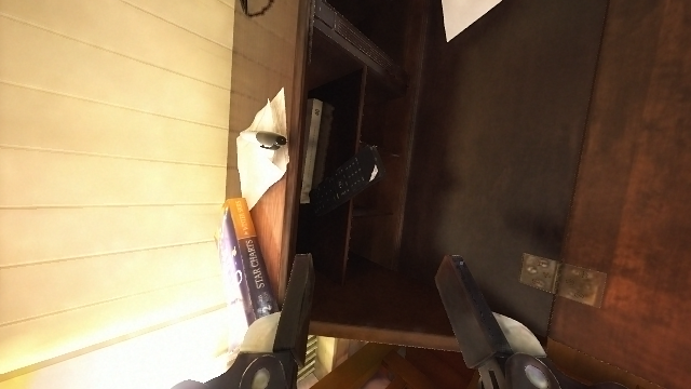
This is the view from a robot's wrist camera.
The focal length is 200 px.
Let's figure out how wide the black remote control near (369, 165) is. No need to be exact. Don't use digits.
Five centimetres.
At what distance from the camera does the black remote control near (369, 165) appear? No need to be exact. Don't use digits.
Twenty-seven centimetres.
